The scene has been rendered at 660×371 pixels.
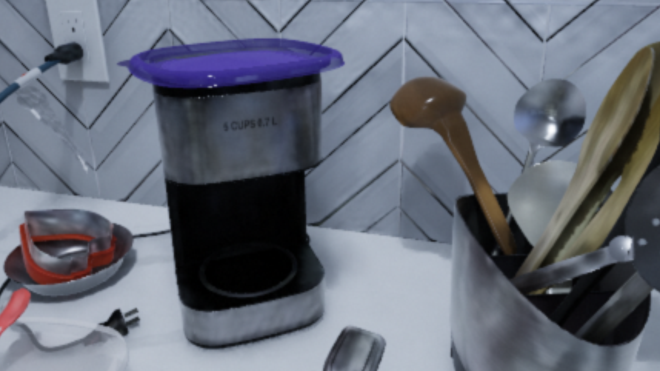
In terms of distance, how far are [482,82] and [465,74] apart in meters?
0.020

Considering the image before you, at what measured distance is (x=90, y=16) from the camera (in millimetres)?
690

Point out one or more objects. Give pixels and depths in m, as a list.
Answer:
- socket (76,8): 0.691 m
- purple lunch box lid (294,51): 0.530 m
- wooden spoon (425,94): 0.523 m

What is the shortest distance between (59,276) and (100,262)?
5.5 centimetres

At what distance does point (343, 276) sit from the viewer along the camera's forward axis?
629mm

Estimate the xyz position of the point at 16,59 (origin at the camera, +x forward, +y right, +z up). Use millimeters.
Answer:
(758, -443, 180)

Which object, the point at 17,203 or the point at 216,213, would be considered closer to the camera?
the point at 216,213

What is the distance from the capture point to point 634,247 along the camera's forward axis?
300 mm

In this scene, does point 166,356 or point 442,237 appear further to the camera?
point 442,237

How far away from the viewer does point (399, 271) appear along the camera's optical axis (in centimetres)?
63.6

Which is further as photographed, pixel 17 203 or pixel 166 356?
pixel 17 203

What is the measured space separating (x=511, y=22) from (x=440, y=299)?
0.993 feet

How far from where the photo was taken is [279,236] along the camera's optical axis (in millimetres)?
628

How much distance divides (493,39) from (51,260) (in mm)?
528

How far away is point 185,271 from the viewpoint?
56.3 centimetres

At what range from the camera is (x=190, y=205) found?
1.888 feet

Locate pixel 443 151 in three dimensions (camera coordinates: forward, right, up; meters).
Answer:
(0.641, 0.135, 0.041)

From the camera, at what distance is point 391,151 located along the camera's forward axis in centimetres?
66.0
